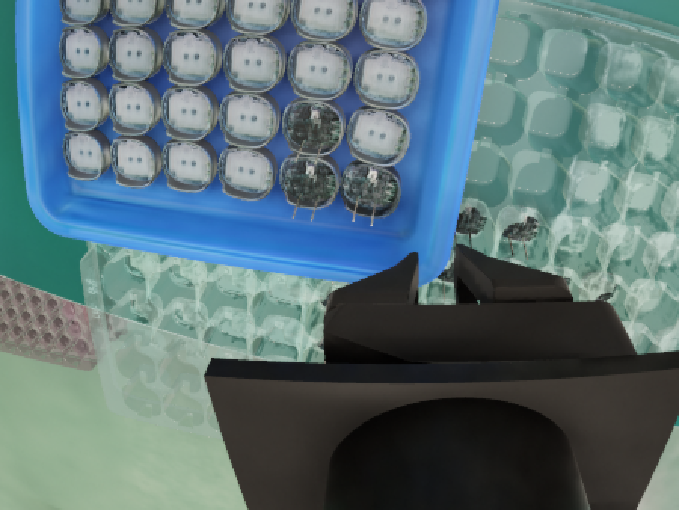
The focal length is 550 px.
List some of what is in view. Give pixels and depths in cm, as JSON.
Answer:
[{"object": "electronic component", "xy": [368, 184], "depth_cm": 25.0}, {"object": "housing", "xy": [145, 153], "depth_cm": 25.7}]

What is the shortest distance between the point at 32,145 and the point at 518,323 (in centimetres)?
24.0

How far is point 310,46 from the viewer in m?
0.226

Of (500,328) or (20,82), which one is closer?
(500,328)

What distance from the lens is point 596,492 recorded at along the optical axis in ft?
0.386

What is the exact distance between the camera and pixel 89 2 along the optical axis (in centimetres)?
22.2

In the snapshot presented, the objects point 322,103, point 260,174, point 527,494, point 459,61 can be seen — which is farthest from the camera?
point 260,174

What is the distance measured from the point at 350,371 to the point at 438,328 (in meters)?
0.025

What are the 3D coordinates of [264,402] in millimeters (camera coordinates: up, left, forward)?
(-30, 16, 110)

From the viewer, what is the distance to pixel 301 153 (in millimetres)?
241

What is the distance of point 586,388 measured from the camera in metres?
0.100

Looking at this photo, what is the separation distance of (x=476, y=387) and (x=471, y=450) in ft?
0.047

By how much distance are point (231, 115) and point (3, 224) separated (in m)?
0.217

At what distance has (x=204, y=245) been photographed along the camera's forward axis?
0.847 feet

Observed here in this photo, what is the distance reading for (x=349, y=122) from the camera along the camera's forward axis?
0.237 m

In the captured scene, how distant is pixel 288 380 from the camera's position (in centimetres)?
10.6

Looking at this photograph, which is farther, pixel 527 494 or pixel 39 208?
pixel 39 208

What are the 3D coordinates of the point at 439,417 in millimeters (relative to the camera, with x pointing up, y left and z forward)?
(-31, -18, 100)
